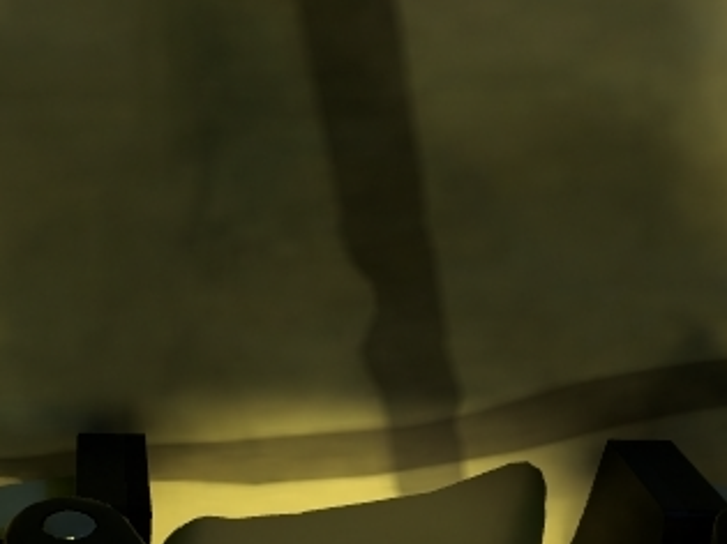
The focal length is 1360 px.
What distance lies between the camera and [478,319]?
0.450 feet

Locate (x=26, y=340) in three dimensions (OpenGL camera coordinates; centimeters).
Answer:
(-3.3, -0.7, -13.1)

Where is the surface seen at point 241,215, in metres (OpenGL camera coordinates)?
(-0.011, 0.005, -0.124)

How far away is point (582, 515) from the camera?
0.524 ft

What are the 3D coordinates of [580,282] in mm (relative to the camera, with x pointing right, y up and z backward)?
(20, -1, -134)

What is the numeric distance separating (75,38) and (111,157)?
1.2 cm

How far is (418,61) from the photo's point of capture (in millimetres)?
112

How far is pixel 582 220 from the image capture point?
0.128m

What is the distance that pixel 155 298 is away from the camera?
13.0 centimetres

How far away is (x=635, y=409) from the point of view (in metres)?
0.150

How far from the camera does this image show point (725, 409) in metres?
0.152

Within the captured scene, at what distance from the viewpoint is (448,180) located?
12.3 cm

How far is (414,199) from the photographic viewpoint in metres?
0.124
